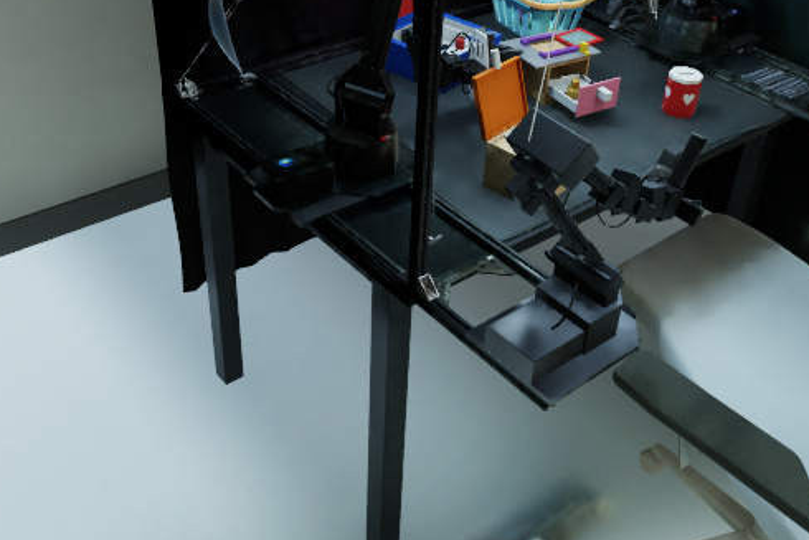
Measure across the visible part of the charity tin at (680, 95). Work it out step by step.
Actual span: about 10.3 cm
Edges: (676, 116), (687, 67)
Span in the image = sqrt((687 - 676)^2 + (116 - 67)^2) = 50 px
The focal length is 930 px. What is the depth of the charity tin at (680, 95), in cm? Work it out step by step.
Distance = focal length * actual span / span in the image = 930 * 10.3 / 50 = 191.6 cm
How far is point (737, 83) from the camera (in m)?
2.07
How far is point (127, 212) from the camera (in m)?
2.81
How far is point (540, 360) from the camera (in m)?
1.21
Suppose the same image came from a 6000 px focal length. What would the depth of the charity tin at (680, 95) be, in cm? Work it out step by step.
Distance = focal length * actual span / span in the image = 6000 * 10.3 / 50 = 1236.0 cm
